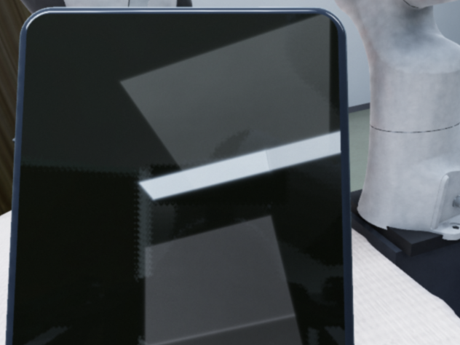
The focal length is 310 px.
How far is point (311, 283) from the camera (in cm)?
6.4
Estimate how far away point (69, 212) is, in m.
0.065
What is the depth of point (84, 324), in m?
0.064
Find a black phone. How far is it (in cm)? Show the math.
Location: (183, 322)
Edge pixels: (8, 287), (353, 287)
Size in the image = 353 - 8 = 345 px
Actual size: about 7.2 cm
Distance = focal length * actual size / size in the image = 310 * 7.2 / 345 = 6.5 cm
